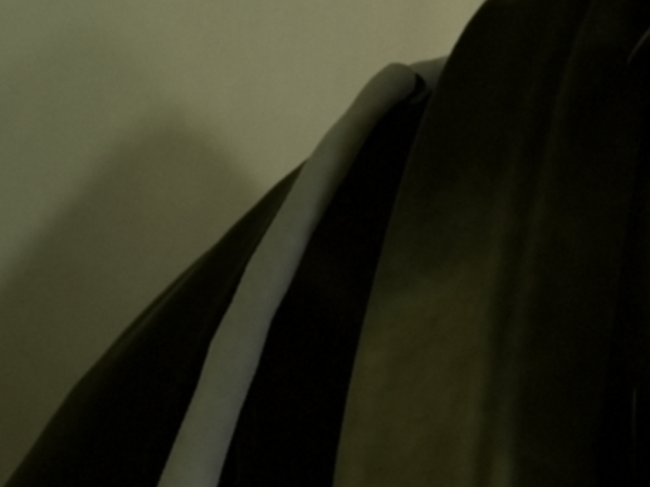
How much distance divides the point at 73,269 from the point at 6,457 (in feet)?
0.190

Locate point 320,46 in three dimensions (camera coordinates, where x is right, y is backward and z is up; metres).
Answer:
(-0.002, -0.576, 0.082)

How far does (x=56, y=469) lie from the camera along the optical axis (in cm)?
19.9

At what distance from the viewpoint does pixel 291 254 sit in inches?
8.78

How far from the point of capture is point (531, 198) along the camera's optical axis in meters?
0.191

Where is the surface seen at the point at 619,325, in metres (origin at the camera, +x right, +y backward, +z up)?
(0.035, -0.169, -0.010)

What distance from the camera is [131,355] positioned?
22.0cm

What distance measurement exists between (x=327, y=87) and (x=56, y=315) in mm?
223

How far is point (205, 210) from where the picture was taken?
0.497 meters

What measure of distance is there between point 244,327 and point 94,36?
0.207m

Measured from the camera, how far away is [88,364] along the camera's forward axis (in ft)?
1.424

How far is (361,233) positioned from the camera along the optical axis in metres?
0.317

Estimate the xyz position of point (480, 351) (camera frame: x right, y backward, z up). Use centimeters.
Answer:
(1.9, -17.3, -1.3)

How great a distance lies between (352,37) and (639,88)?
0.421 meters

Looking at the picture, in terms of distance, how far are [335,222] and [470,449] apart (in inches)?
5.71

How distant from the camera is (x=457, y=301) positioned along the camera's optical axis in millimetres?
183

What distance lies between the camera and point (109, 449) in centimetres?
19.6
